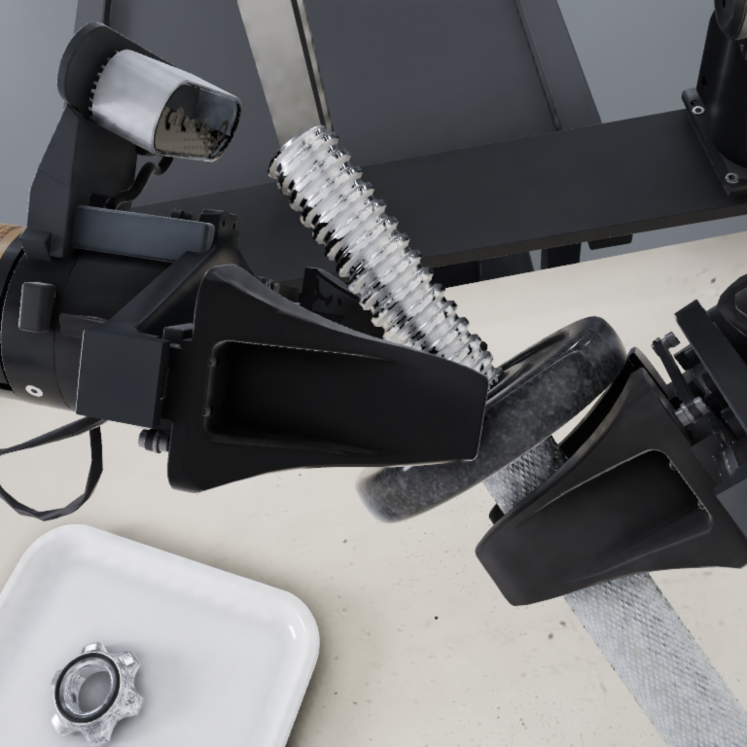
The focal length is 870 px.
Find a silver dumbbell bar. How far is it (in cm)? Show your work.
Pixel: (334, 186)
Opposite edges: (351, 292), (411, 249)
Span in pixels = √((411 − 351)² + (292 − 249)²) = 74 px
Real span ≈ 2.2 cm
Distance from the camera = focal length × real span ÷ span in pixels = 870 × 2.2 ÷ 74 = 25.9 cm
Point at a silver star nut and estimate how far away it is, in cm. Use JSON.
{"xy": [69, 687], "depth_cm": 48.5}
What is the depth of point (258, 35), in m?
0.533
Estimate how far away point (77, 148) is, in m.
0.257
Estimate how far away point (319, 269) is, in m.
0.332
